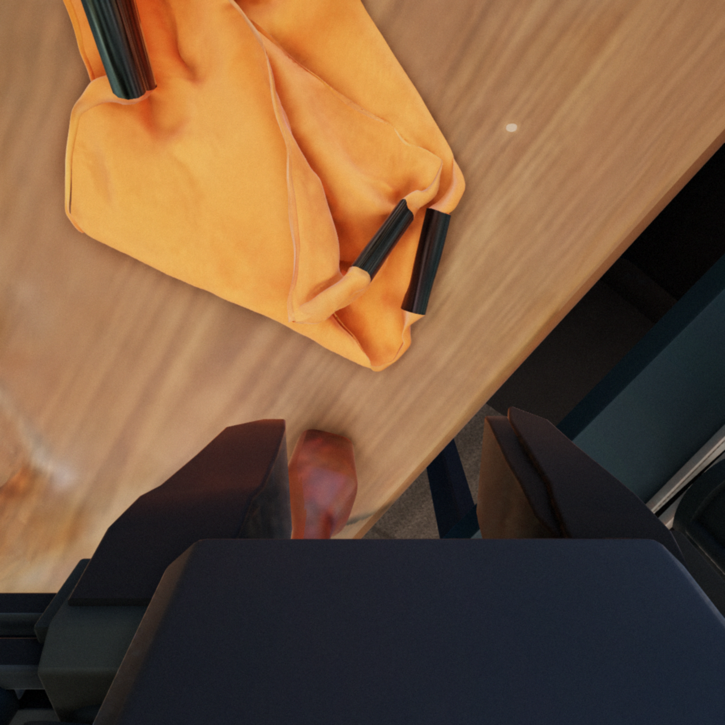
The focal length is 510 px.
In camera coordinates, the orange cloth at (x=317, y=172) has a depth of 0.21 m.
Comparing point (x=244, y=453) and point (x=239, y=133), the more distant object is point (x=239, y=133).
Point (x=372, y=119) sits 0.22 m from the camera.
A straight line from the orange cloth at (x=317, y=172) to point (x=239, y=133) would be 0.03 m long.
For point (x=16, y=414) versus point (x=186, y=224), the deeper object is point (x=16, y=414).
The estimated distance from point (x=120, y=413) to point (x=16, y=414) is 0.06 m.
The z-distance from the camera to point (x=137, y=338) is 0.26 m.
